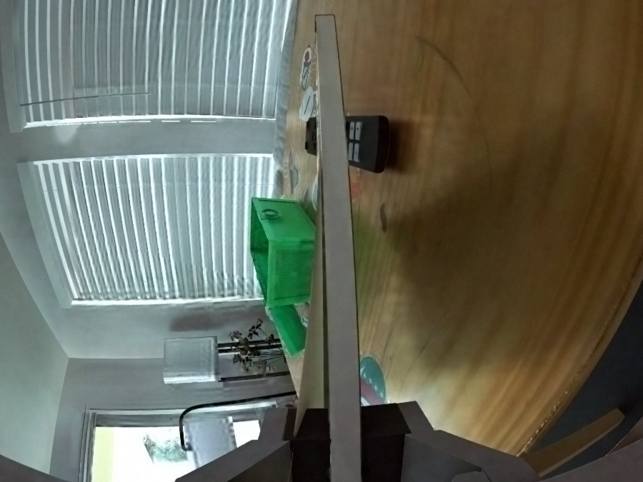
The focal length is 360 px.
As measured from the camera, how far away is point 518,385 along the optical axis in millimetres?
125

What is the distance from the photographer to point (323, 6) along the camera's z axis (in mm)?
337

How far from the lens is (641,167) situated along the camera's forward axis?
0.074m

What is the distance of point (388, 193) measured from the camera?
0.232 meters

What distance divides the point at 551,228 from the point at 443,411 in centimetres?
11.6

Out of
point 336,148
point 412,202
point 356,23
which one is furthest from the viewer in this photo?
point 356,23

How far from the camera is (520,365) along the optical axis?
12.5 cm

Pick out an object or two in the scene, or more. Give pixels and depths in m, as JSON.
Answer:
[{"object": "green container", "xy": [271, 233], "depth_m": 0.349}, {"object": "book", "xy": [335, 300], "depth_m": 0.072}]

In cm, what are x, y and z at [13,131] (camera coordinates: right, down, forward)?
(-133.1, -46.2, 109.8)

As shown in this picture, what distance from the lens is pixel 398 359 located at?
0.734ft

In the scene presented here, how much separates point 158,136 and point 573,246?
5.057 ft

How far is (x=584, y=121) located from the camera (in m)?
0.093

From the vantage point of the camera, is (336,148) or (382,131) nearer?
(336,148)

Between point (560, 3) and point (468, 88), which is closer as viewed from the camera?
point (560, 3)

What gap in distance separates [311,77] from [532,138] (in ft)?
1.065

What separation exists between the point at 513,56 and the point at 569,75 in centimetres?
3.0

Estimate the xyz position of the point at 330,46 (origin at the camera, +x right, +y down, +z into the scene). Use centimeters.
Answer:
(0.3, -5.7, 9.5)

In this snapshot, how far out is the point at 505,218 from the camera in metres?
0.134
